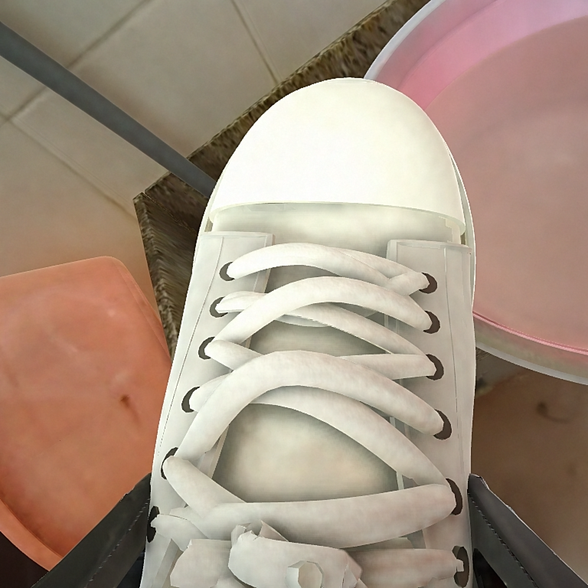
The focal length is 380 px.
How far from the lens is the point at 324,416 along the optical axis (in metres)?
0.070

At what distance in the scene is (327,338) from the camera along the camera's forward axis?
0.313ft

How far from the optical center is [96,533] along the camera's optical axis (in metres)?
0.071

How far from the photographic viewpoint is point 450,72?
26.6 cm

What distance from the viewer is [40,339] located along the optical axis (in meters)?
0.331

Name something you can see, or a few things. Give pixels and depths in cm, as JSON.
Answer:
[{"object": "white sneaker", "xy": [277, 379], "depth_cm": 6.9}]

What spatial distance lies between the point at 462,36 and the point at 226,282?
0.258 metres

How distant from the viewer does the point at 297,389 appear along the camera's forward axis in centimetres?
7.2

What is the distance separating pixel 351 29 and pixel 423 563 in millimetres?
514

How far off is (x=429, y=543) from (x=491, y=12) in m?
0.309

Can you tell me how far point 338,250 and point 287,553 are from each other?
69 millimetres

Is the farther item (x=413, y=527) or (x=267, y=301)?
(x=267, y=301)

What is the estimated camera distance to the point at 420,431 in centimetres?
7.9

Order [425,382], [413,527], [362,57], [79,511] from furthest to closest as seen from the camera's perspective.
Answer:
1. [362,57]
2. [79,511]
3. [425,382]
4. [413,527]

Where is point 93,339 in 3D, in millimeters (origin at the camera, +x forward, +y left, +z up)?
(344, 183, -41)

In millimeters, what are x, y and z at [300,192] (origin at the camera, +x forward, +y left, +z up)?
(119, -2, 32)

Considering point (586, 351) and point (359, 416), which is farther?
point (586, 351)

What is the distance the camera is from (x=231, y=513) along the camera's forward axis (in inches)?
2.46
